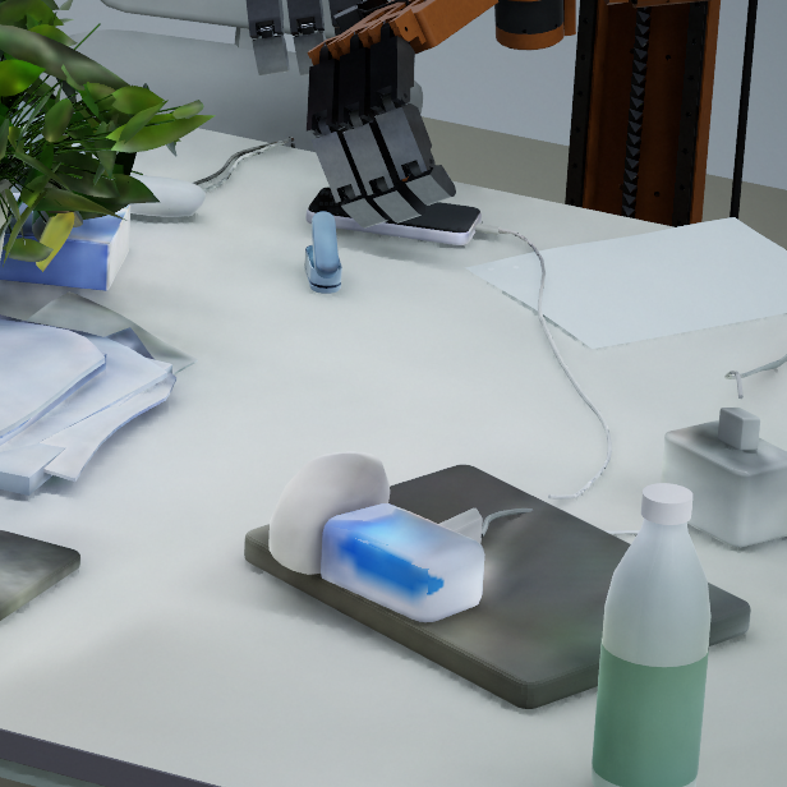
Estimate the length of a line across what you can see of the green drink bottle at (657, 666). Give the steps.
Actual span ≈ 7.7 cm
Edge pixels: (599, 661), (706, 671)
Span in the image = √((706 − 599)² + (671 − 661)²) = 107 px
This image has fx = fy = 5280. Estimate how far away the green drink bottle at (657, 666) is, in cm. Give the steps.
Distance from the camera = focal length × actual span ÷ span in the image = 5280 × 7.7 ÷ 107 = 380.0 cm
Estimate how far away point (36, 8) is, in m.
4.624
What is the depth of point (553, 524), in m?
4.223
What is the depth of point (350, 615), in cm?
410.3
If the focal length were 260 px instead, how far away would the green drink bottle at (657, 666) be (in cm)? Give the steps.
Distance from the camera = focal length × actual span ÷ span in the image = 260 × 7.7 ÷ 107 = 18.7 cm
